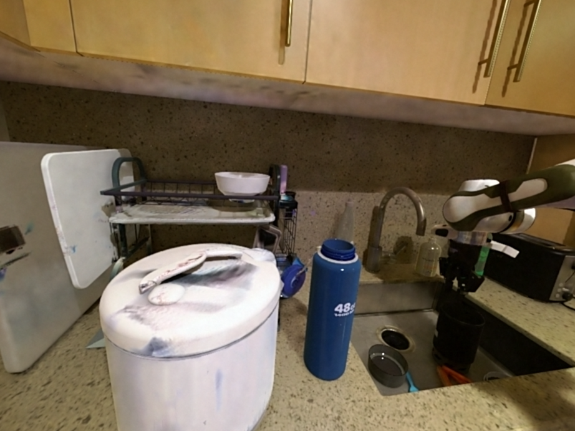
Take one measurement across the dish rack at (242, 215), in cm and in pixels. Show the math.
Physical span ≈ 44.5 cm
Edges: (109, 220), (298, 203)
Apparent span = √((298 − 109)² + (220 − 203)²) = 190 px
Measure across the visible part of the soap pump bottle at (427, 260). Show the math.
Physical span ≈ 13.5 cm
Edges: (424, 275), (431, 243)
Apparent span = √((431 − 424)² + (275 − 243)²) = 33 px
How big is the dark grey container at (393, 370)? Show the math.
Physical span ≈ 11.0 cm
Edges: (380, 383), (392, 348)
Apparent span = √((392 − 380)² + (383 − 348)²) = 37 px
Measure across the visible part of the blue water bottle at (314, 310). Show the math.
Physical span ≈ 27.2 cm
Edges: (306, 367), (325, 240)
Apparent span = √((325 − 306)² + (367 − 240)²) = 128 px
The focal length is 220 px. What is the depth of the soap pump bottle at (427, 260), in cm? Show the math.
Depth = focal length × physical span / apparent span = 220 × 13.5 / 33 = 90.0 cm
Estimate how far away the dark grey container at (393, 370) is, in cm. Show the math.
Depth = focal length × physical span / apparent span = 220 × 11.0 / 37 = 65.4 cm
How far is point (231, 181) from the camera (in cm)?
58.1
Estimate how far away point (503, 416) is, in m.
0.408
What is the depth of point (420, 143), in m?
0.881
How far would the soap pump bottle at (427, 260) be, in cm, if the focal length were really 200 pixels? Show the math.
Depth = focal length × physical span / apparent span = 200 × 13.5 / 33 = 81.8 cm
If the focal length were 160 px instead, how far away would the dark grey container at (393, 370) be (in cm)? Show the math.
Depth = focal length × physical span / apparent span = 160 × 11.0 / 37 = 47.6 cm
